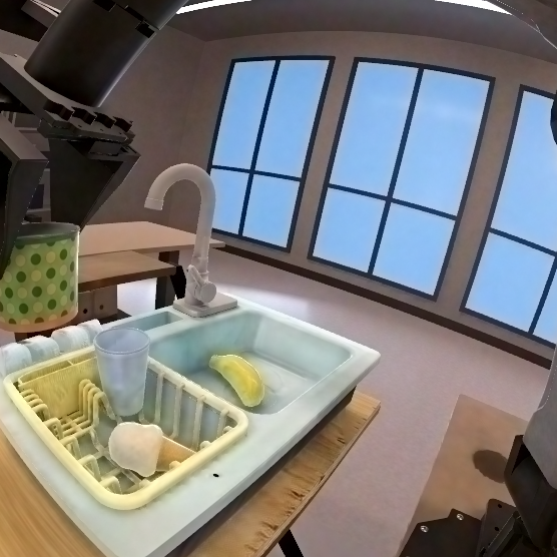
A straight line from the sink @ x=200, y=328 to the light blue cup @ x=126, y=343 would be 13.1 cm long.
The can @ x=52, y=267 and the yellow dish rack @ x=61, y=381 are 14.1 cm apart.
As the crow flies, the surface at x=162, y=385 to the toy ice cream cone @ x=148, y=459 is 8.6 cm.
